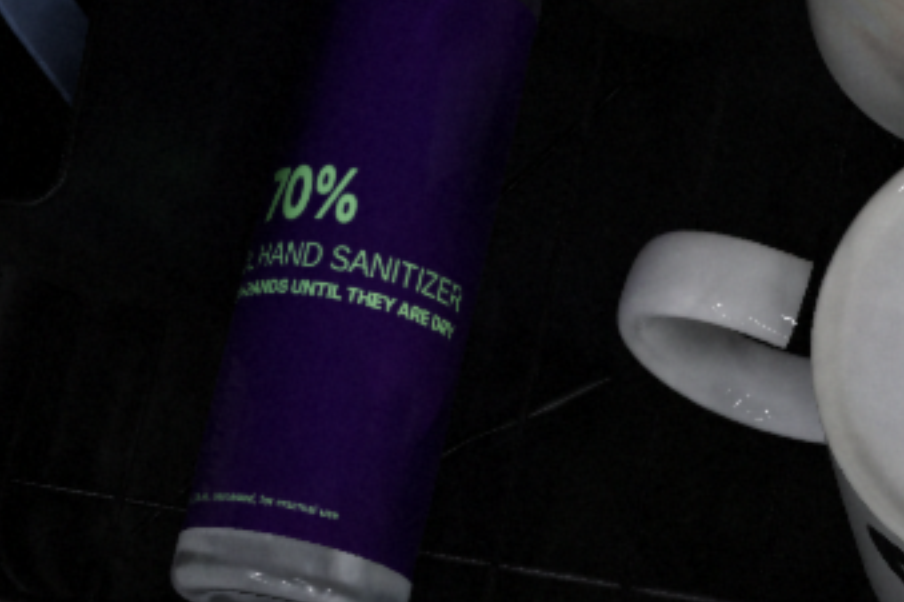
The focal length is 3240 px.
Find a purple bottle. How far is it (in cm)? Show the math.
Position in the image: (390, 278)
Edges: (253, 230), (479, 282)
Size in pixels = sqrt((479 - 253)^2 + (282 - 230)^2) = 232 px
Real size ≈ 4.7 cm
Depth = focal length * real size / size in pixels = 3240 * 4.7 / 232 = 65.6 cm
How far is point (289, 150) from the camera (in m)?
0.65
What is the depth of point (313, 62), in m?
0.66
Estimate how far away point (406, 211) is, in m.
0.64
